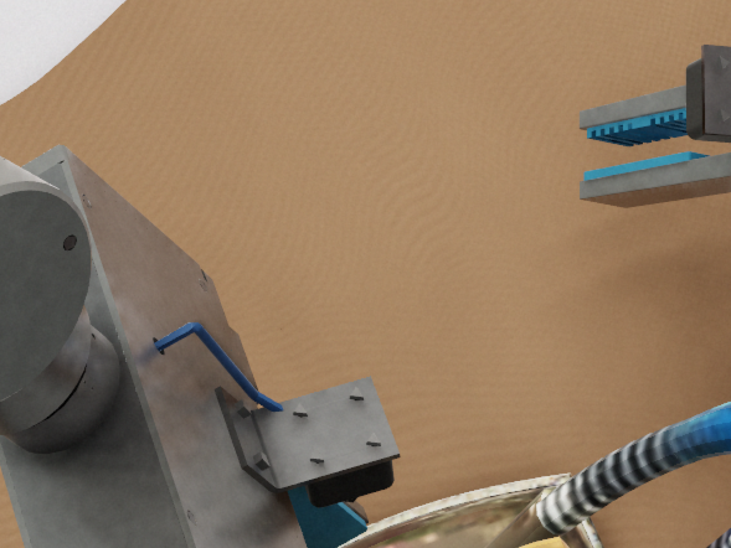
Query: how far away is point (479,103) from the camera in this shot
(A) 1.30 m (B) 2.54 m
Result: (A) 1.30 m
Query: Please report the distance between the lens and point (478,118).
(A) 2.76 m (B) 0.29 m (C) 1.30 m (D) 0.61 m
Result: (C) 1.30 m
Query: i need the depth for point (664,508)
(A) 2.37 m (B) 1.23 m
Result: (B) 1.23 m
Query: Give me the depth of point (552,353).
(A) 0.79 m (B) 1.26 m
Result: (B) 1.26 m
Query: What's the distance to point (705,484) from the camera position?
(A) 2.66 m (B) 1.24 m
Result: (B) 1.24 m
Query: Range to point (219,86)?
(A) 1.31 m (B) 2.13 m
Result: (A) 1.31 m
